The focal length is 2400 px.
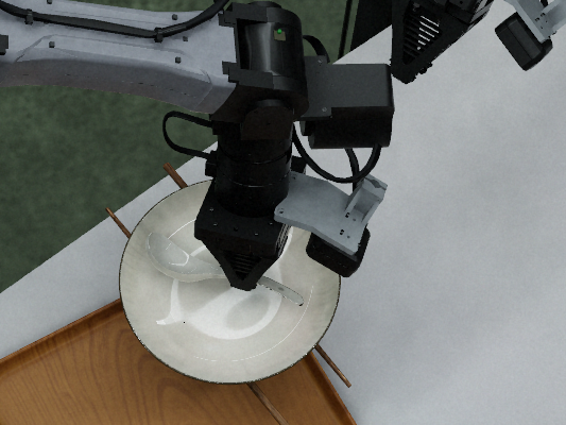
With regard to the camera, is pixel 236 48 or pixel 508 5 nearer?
pixel 236 48

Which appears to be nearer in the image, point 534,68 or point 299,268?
point 299,268

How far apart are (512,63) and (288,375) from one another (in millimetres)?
360

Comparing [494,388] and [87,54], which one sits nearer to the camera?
[87,54]

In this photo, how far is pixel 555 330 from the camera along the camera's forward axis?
2.037 meters

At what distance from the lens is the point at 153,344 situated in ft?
6.270

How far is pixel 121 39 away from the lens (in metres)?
1.655

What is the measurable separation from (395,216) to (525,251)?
0.379ft

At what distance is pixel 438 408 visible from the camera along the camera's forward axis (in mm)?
2003

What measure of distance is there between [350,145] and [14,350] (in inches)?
15.11

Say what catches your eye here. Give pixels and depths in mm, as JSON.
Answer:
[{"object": "white ceramic spoon", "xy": [163, 247], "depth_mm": 1937}, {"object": "brown wooden chopstick", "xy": [251, 386], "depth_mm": 1920}]

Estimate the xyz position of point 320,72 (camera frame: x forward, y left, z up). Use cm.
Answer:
(176.7, -2.7, 10.3)

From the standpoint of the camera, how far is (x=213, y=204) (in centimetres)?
184.1

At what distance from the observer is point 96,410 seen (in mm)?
1984

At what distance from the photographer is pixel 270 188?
1.815 meters

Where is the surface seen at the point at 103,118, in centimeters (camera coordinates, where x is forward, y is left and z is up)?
(278.9, 20.9, 10.9)

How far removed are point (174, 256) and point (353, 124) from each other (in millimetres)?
235

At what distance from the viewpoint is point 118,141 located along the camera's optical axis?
2.778 metres
